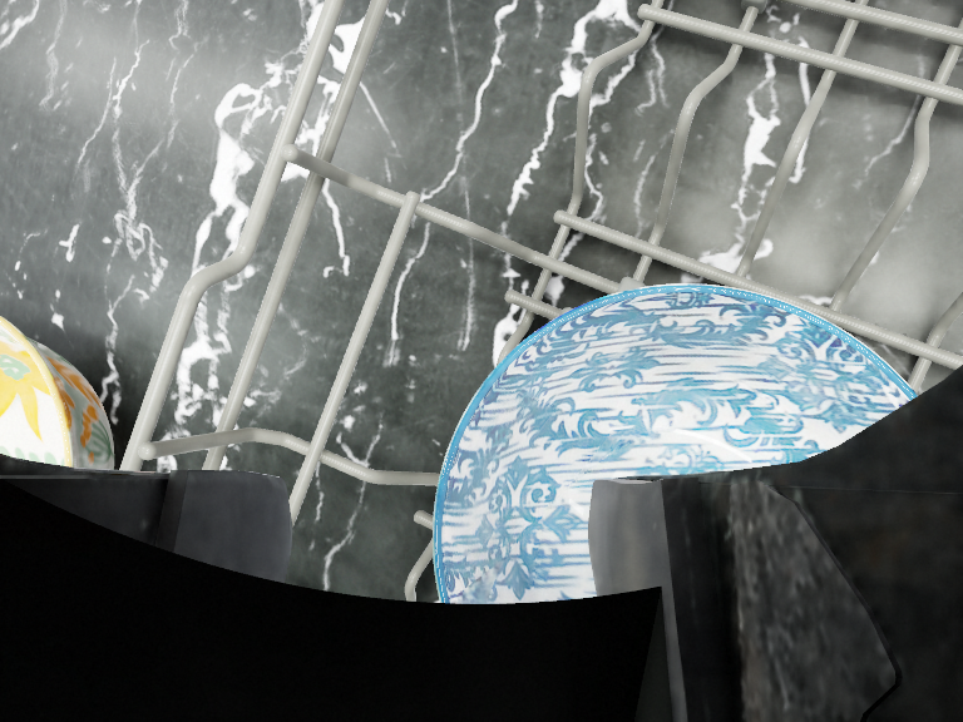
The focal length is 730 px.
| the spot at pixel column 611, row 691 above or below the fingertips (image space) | below |
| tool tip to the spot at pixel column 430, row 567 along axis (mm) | 95 |
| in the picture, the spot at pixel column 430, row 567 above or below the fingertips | below |
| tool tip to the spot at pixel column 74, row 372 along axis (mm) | 145 |
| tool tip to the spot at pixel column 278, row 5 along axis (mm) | 229 |
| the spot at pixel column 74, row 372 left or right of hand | left |
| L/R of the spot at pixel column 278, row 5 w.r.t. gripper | left |
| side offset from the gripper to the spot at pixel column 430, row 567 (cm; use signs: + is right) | -1.4 |
